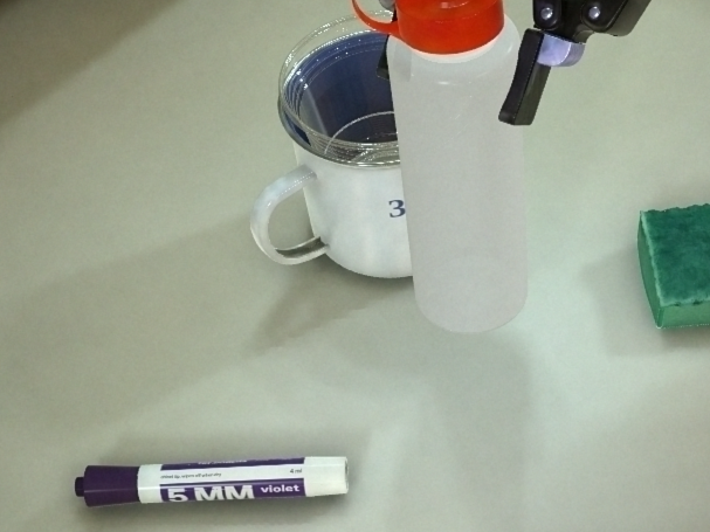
1. At what distance from the camera does the green sponge at (696, 260) appear? Report lengths in cm. Leave out the unit.
68
2. depth of the squeeze bottle at (460, 216)
Report lengths in cm. Leave out the unit.
59
3. Distance of the spot at (156, 83) from camera < 52 cm? Answer yes or no.
no
4. Checking: how far is the spot at (428, 353) from my camera right now? Report lengths in cm. Leave out the unit.
69
5. Depth-wise, which is further back, the spot at (152, 178) or the spot at (494, 378)?
spot at (152, 178)
